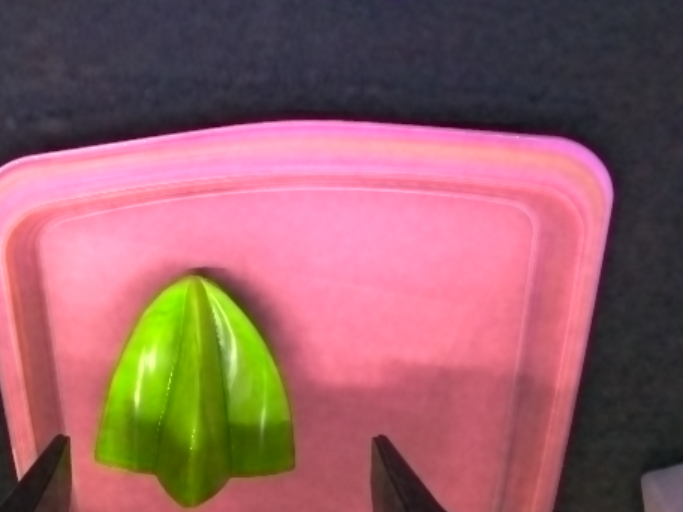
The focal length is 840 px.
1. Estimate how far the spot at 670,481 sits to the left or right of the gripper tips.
129 mm right.
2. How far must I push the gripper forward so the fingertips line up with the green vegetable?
21 mm.
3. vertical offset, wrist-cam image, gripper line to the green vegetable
8 mm up.
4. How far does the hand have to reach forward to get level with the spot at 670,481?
61 mm.
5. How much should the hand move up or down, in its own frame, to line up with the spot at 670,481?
40 mm down.
